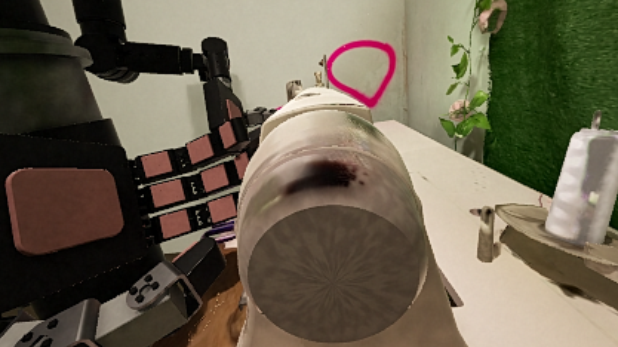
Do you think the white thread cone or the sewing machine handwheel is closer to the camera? The sewing machine handwheel
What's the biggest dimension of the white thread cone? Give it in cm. 11 centimeters
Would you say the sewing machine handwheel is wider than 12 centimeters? No
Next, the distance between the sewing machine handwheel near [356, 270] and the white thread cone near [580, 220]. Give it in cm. 29 centimeters
